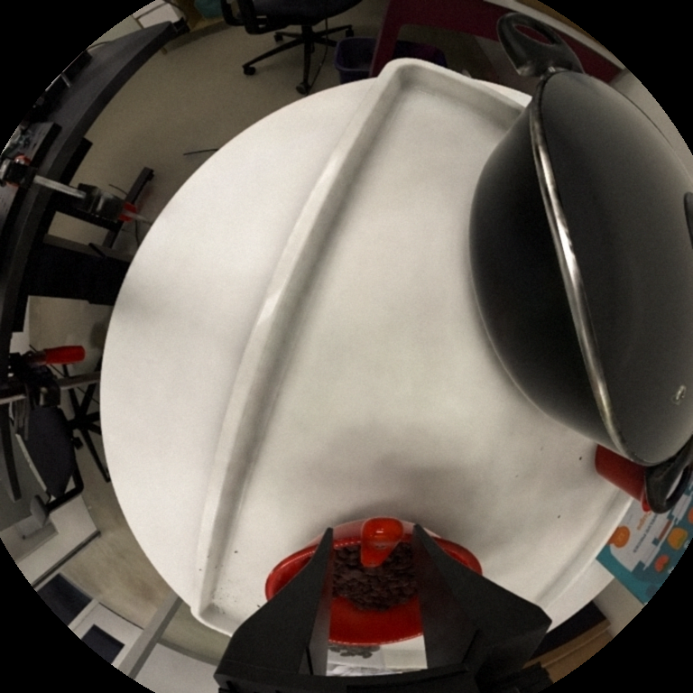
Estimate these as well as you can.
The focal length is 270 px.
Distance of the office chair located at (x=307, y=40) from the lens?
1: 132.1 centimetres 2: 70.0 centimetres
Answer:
2
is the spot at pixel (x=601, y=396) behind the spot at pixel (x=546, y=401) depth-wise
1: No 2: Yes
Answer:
1
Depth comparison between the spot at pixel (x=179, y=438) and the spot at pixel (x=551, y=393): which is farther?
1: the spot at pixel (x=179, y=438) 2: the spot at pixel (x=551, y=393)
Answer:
1
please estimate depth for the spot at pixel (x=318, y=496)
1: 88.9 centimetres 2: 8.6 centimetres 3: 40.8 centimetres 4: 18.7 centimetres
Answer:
4
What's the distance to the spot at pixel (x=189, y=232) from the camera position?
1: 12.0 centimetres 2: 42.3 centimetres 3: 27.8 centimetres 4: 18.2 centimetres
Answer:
4
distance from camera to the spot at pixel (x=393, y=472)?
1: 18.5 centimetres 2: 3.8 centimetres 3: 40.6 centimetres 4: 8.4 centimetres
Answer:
1
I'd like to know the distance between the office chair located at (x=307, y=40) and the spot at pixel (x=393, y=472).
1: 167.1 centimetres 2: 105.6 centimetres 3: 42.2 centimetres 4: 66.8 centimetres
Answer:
1
